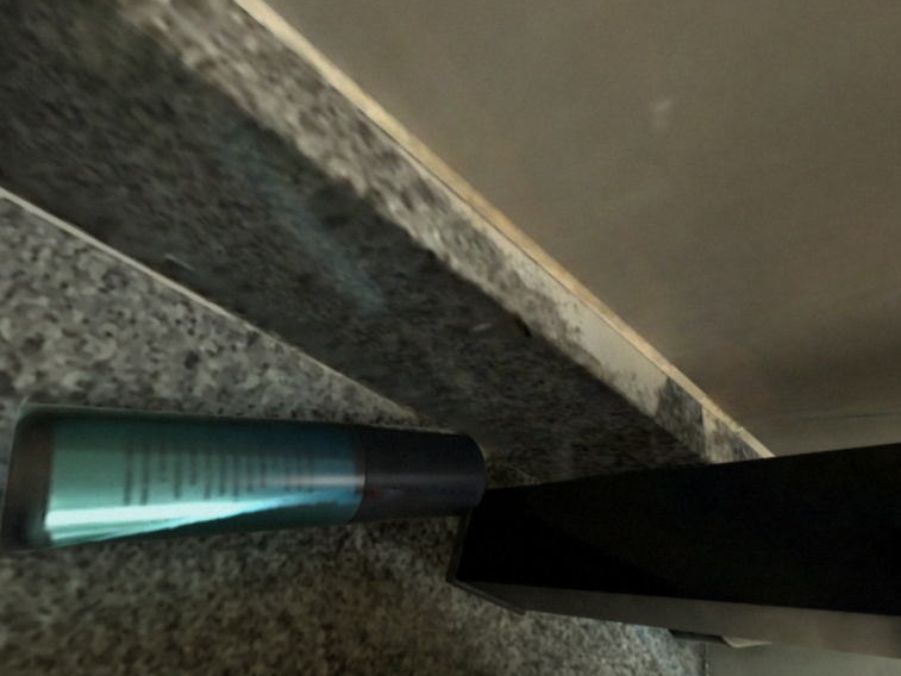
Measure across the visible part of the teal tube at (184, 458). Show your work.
Physical size ≈ 2.6 cm
Edges: (180, 537), (187, 413)
Size in the image = √((187 − 180)² + (537 − 413)²) = 124 px
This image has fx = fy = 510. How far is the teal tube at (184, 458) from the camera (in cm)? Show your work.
Distance from the camera = focal length × physical size ÷ size in the image = 510 × 2.6 ÷ 124 = 10.7 cm
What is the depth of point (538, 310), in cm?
11.9
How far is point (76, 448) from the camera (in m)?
0.09
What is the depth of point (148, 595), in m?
0.11
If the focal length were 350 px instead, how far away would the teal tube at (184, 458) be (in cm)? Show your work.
Distance from the camera = focal length × physical size ÷ size in the image = 350 × 2.6 ÷ 124 = 7.3 cm
